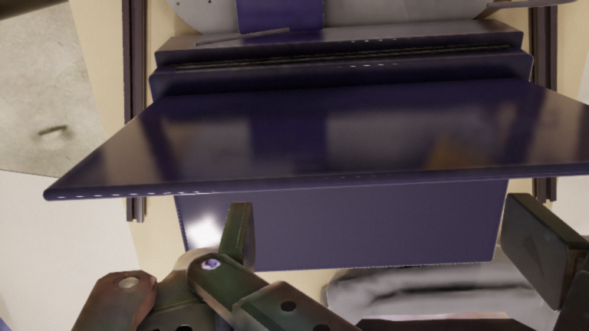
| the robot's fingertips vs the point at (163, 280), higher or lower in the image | higher |
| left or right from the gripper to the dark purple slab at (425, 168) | right |
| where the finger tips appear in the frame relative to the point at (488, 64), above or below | below |
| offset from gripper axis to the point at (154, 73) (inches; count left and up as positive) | (+7.0, +0.0) |
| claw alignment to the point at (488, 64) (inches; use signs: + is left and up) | (-7.3, +0.4) |
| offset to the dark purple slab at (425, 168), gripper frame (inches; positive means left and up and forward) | (-2.0, -0.8, +3.9) |
